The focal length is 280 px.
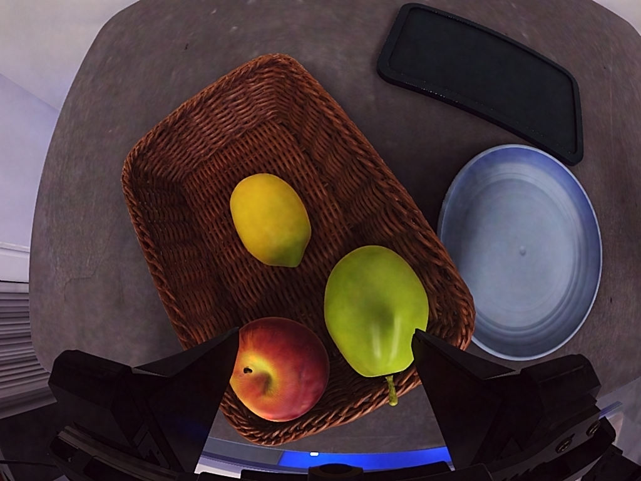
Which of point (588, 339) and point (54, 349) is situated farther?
point (54, 349)

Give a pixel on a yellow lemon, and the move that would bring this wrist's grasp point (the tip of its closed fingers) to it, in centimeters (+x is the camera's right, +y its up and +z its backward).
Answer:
[272, 215], offset (-3.6, 6.6, -5.1)

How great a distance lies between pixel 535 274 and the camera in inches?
8.27

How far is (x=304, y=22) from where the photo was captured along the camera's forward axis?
0.284m

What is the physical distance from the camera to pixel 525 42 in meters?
0.244

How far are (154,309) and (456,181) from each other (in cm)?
32.2

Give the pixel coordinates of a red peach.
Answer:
[277,372]

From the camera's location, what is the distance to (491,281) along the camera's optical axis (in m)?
0.216

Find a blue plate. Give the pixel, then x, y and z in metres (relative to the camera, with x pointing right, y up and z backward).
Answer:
[554,270], at (0.234, -0.030, -0.207)

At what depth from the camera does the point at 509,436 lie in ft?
0.174

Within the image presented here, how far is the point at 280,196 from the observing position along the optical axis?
18.7cm

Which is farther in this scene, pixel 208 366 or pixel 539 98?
pixel 539 98

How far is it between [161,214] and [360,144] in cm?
17.9

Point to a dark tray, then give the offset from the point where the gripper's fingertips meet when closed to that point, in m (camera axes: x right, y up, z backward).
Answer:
(540, 109), offset (0.252, 0.202, -0.097)

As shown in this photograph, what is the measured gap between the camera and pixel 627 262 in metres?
0.192

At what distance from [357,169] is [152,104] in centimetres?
30.4

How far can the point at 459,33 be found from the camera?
0.822 feet

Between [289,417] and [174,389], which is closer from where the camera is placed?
[174,389]

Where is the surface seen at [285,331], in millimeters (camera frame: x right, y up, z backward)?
(-21, -56, -164)

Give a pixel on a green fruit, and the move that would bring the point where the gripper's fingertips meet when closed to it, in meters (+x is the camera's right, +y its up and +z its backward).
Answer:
(382, 309), offset (0.029, 0.013, -0.015)

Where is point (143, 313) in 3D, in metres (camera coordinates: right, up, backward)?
(-0.198, -0.082, -0.259)

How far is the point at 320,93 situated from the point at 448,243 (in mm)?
164
